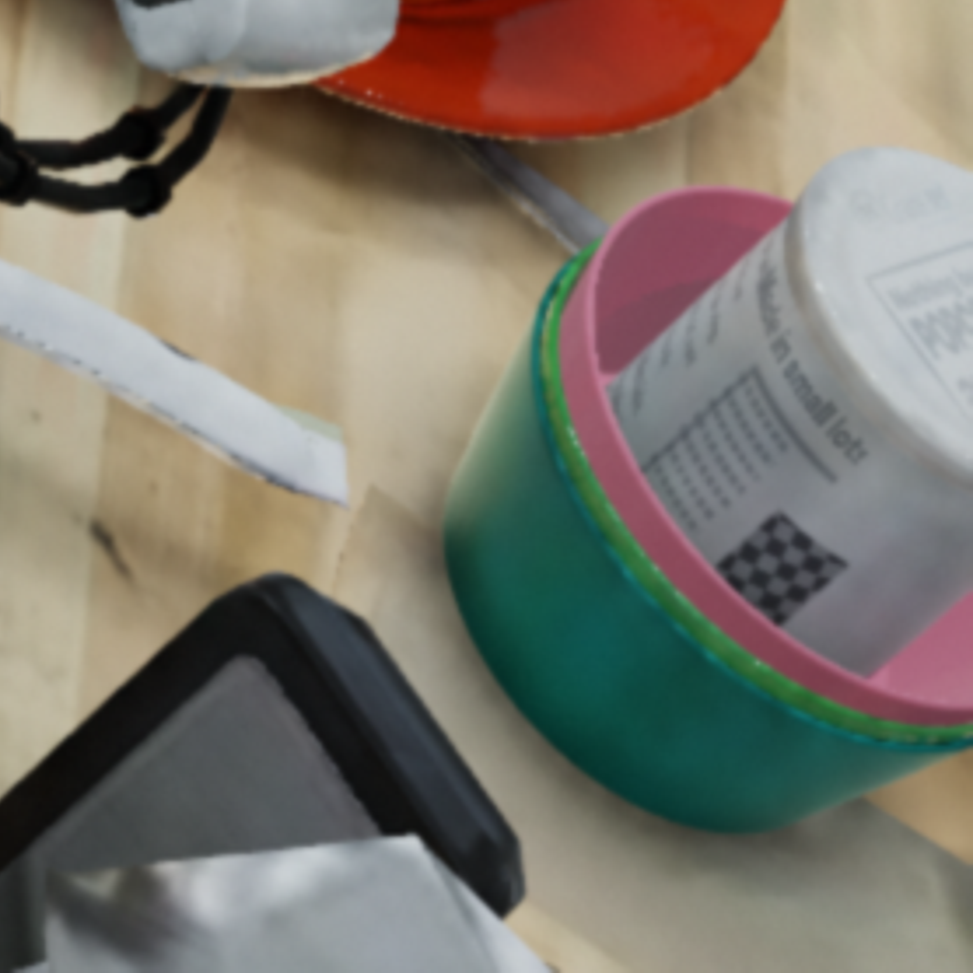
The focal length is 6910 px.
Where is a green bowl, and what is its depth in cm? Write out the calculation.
Location: (579, 586)
Opposite edges: (497, 389), (816, 811)
Apparent size = sqrt((816 - 497)**2 + (811 - 389)**2) = 529 px
True size ~ 9.9 cm
Distance from the camera = focal length * true size / apparent size = 6910 * 9.9 / 529 = 129.3 cm
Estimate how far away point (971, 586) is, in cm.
128.6
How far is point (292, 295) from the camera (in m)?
1.35
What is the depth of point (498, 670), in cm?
130.9
